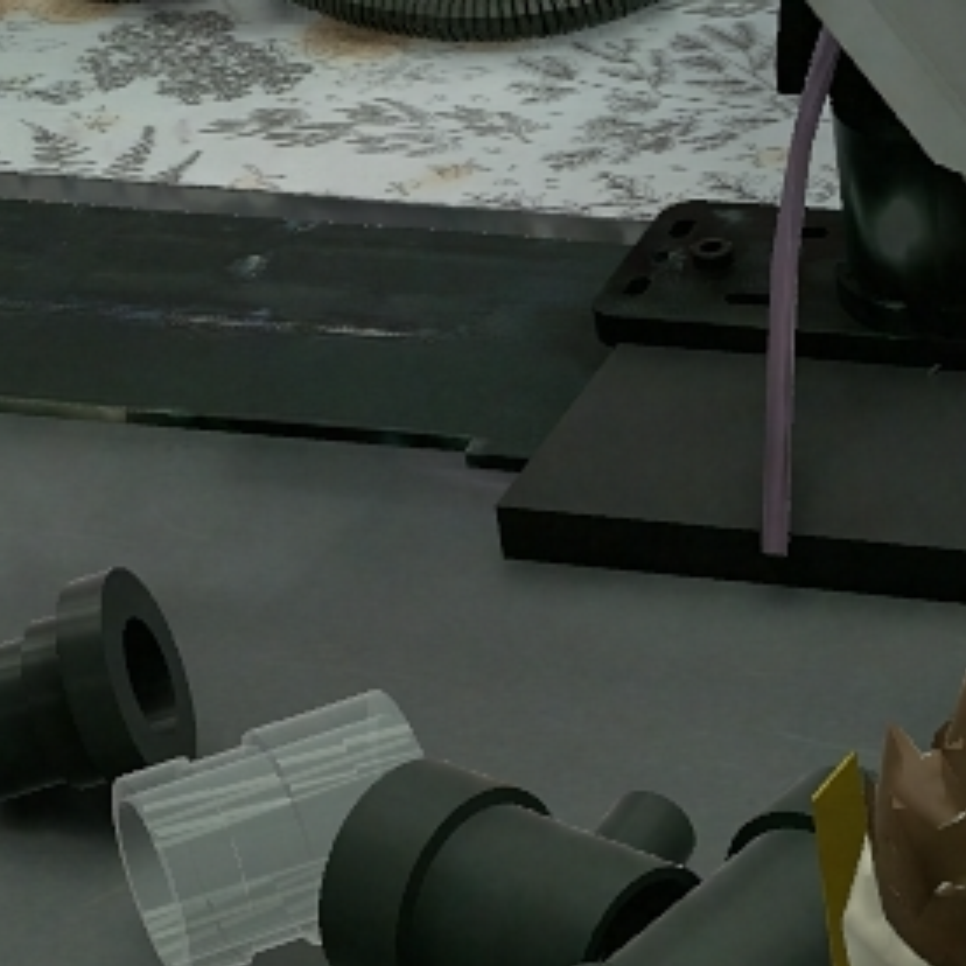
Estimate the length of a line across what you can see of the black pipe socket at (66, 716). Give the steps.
Physical span ≈ 4.4 cm
Edges: (38, 619), (87, 786)
Apparent span = sqrt((87 - 38)^2 + (786 - 619)^2) = 174 px
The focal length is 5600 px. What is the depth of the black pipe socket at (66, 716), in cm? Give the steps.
Distance = focal length * physical span / apparent span = 5600 * 4.4 / 174 = 141.6 cm
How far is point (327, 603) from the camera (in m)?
1.49
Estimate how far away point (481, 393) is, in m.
1.57
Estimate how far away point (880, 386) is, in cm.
151.4
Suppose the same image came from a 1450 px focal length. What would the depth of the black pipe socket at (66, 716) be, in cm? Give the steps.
Distance = focal length * physical span / apparent span = 1450 * 4.4 / 174 = 36.7 cm
